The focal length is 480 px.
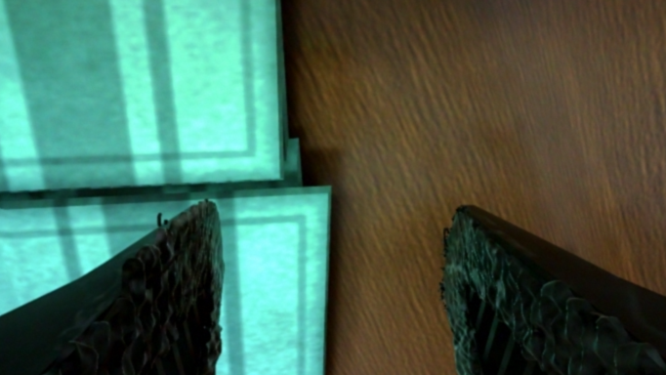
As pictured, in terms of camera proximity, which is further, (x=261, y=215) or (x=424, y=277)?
(x=424, y=277)

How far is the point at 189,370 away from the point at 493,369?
4.5cm

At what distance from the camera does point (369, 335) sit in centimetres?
15.5

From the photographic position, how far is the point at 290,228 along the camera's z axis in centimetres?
12.3

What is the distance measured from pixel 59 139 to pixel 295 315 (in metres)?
0.07

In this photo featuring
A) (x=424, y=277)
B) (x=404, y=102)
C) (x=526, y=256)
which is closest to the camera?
(x=526, y=256)

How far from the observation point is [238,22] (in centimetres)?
10.5

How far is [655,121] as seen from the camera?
0.15 meters

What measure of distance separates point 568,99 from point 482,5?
39 millimetres

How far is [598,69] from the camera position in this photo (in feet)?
0.45

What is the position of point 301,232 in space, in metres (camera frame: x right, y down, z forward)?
(-0.008, 0.012, 0.124)

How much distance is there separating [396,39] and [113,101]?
70 millimetres

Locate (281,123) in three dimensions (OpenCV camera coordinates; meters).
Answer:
(-0.013, -0.016, 0.116)

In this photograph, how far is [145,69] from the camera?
0.10 meters

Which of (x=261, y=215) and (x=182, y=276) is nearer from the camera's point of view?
(x=182, y=276)

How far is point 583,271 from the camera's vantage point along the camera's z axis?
5.2 cm

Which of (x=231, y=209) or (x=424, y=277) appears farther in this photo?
(x=424, y=277)

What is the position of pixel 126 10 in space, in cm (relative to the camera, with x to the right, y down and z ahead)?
(-4.3, -3.7, 10.0)

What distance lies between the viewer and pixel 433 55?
12.5 centimetres

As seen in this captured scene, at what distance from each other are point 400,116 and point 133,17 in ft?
0.23

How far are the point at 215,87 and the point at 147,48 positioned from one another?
0.02m

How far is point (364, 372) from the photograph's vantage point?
160 mm

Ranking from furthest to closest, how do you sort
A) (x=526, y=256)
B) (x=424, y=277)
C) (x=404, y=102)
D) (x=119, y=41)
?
(x=424, y=277) > (x=404, y=102) > (x=119, y=41) > (x=526, y=256)
